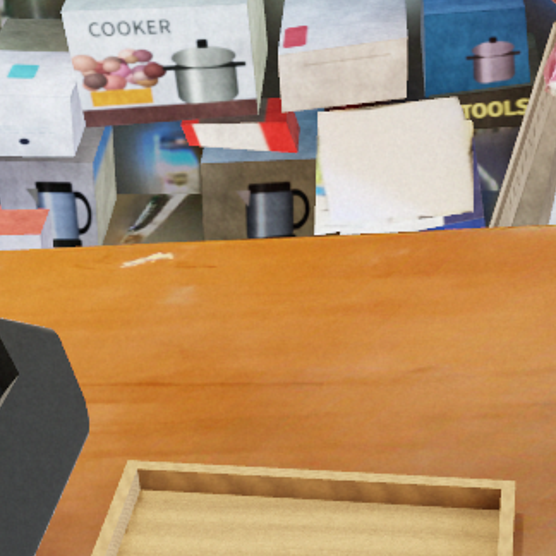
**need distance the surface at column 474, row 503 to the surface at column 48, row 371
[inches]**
~18.7 inches.

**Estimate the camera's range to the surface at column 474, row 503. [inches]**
~34.2 inches.

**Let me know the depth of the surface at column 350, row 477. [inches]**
~34.5 inches.

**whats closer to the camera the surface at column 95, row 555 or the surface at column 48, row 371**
The surface at column 48, row 371.

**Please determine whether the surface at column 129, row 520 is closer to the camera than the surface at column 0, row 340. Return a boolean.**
False

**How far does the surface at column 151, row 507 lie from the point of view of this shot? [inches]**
~35.0 inches.

